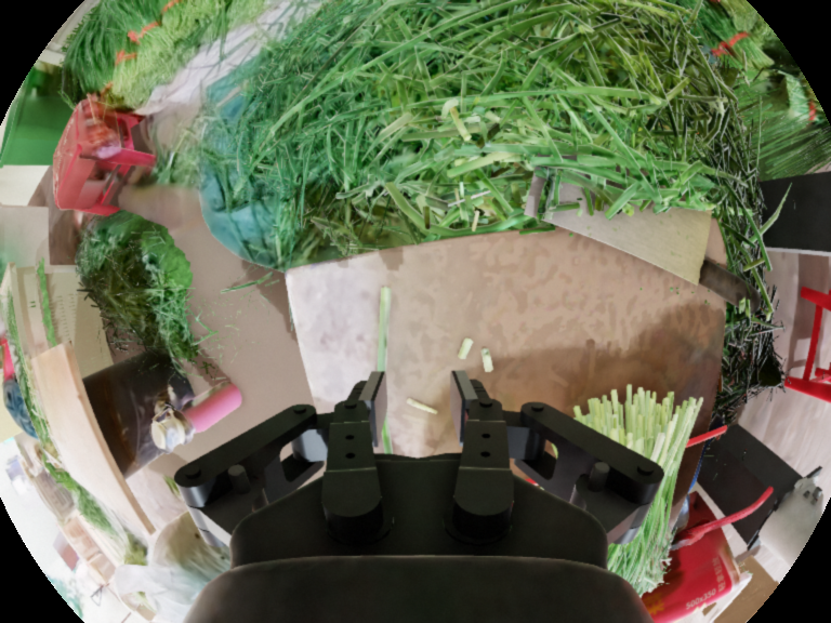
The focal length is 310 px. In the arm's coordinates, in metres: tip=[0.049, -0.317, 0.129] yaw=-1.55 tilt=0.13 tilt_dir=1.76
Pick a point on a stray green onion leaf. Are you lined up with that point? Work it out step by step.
Stray green onion leaf: pixel (384, 295)
Going straight down, the gripper lands at: (435, 336)
Gap right in the picture: about -0.041 m
Gap up in the picture: about 0.033 m
Picture right, in the arm's axes = (cos(yaw), sin(yaw)) = (cos(-1.55), sin(-1.55)) = (0.021, -1.000)
Picture up, in the arm's axes = (-sin(yaw), cos(yaw)) = (1.000, 0.021)
Move = gap right * picture right + gap up * picture up = -0.041 * (0.021, -1.000) + 0.033 * (1.000, 0.021) = (0.032, 0.042) m
Target = tip + move = (0.049, -0.317) + (0.032, 0.042) = (0.081, -0.275) m
Length of the move = sqrt(0.032^2 + 0.042^2) = 0.053 m
Lined up (within 0.02 m)? 0.053 >= 0.02, so no
